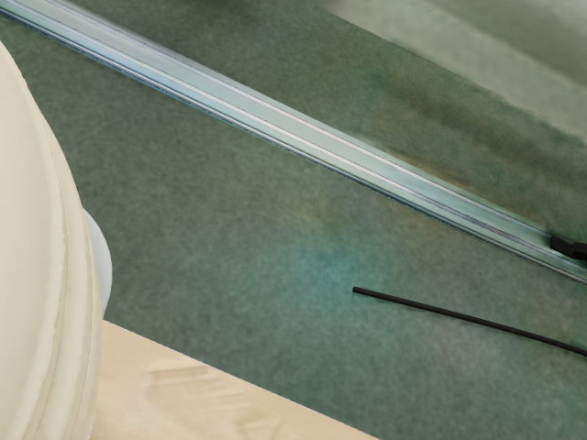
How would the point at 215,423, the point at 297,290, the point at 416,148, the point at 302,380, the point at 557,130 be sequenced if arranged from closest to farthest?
the point at 215,423, the point at 302,380, the point at 297,290, the point at 416,148, the point at 557,130

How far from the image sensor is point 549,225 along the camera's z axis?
1.281 metres

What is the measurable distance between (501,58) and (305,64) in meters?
0.488

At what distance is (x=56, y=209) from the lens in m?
0.099

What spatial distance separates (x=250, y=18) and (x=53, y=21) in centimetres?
38.1

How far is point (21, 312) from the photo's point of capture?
0.086 m

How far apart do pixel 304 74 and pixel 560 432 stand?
0.796m

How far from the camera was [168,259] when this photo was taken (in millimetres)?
1015

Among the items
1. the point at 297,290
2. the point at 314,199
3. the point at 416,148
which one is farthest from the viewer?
the point at 416,148

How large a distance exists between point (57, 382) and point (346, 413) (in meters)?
0.933

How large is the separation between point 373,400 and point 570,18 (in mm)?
1146

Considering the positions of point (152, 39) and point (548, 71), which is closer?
point (152, 39)

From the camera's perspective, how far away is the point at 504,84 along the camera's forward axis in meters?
1.432

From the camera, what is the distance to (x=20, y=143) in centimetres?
9.2

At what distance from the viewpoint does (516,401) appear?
108.1 centimetres

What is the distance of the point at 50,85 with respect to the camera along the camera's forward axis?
1.096 metres

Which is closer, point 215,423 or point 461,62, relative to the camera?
point 215,423

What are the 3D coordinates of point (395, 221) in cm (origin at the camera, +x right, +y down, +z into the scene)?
(18.7, 0.3, 117.6)

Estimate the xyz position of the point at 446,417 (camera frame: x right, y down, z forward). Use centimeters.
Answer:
(24.4, 31.6, 103.0)

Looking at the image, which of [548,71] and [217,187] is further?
[548,71]

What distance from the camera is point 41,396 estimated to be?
0.309 feet

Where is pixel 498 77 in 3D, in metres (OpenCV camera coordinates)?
(0.457, -0.318, 1.437)

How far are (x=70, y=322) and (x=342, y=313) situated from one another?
0.973 m
